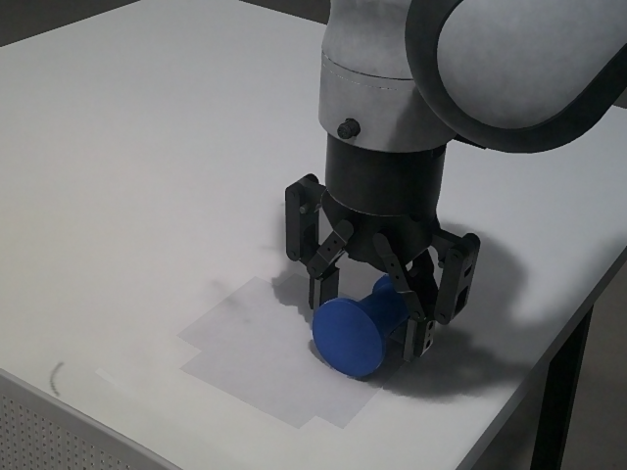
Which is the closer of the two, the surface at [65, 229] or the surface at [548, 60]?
Looks like the surface at [548, 60].
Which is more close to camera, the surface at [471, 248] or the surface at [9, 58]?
That's the surface at [471, 248].
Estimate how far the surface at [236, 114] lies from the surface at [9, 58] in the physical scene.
Looks like 12.2 in.
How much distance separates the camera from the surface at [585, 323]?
It's roughly 41.1 in from the lens.
